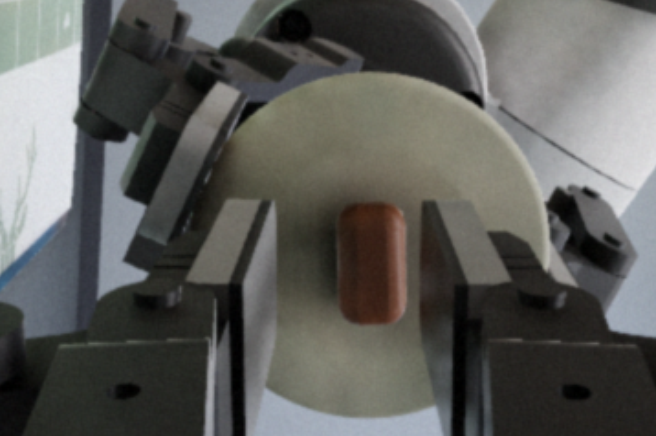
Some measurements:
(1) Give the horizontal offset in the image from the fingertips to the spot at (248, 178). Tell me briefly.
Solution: Estimate: 0.6 inches to the left.
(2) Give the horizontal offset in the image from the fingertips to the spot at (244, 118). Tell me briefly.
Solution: Estimate: 0.9 inches to the left.
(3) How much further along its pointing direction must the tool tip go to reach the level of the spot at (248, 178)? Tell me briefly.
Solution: 0.9 inches.
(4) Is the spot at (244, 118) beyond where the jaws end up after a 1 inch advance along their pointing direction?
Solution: yes
